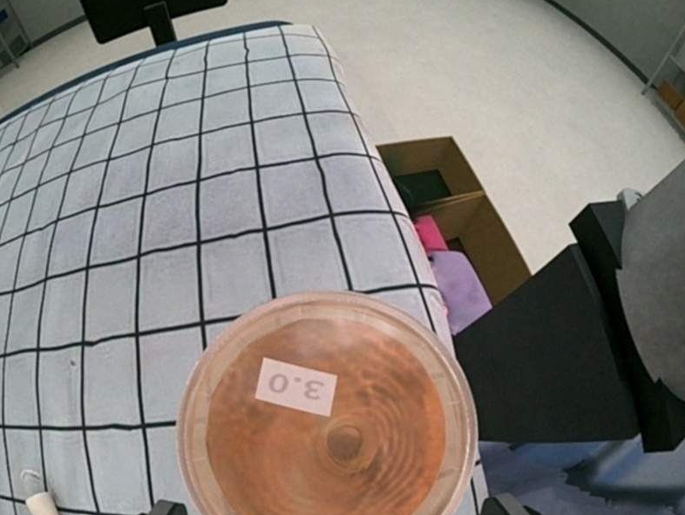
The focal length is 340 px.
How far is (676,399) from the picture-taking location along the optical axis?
122 millimetres

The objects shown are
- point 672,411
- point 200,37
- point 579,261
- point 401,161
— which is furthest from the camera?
point 401,161

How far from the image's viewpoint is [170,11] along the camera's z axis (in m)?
0.67

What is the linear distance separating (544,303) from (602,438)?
0.12 m

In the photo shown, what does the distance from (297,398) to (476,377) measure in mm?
337

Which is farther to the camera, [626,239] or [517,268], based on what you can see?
[517,268]

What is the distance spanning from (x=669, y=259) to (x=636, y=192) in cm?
9.8

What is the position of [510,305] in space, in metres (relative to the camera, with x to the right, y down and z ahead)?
(0.154, 0.041, 0.279)

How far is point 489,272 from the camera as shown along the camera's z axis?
0.74 m

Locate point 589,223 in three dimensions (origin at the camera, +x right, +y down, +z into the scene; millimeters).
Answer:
(167, -27, 185)

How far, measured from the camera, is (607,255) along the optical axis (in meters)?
0.17

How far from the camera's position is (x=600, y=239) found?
0.18 metres

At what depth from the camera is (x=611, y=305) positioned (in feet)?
0.56

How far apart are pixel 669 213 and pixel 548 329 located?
0.431 feet

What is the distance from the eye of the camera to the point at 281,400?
8.1 centimetres

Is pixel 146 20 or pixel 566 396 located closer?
pixel 566 396

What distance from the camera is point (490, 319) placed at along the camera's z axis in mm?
316
